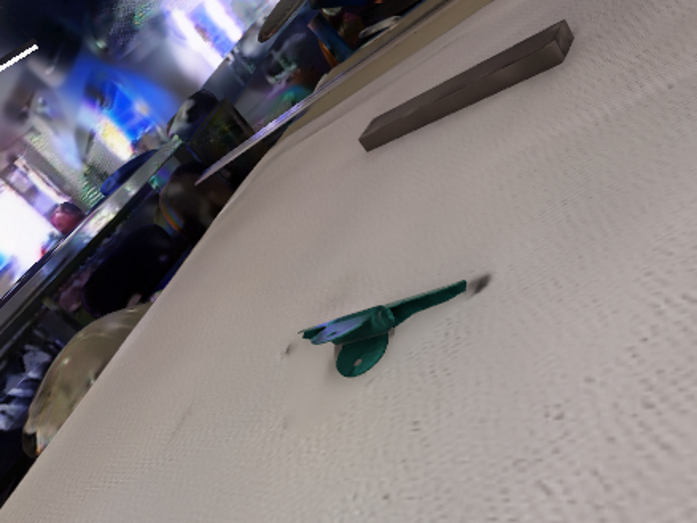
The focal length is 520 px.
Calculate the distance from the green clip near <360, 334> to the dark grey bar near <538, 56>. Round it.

13 inches

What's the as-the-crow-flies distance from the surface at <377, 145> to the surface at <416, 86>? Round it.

6 inches

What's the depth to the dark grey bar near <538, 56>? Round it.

20 inches

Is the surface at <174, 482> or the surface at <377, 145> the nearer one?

The surface at <174, 482>

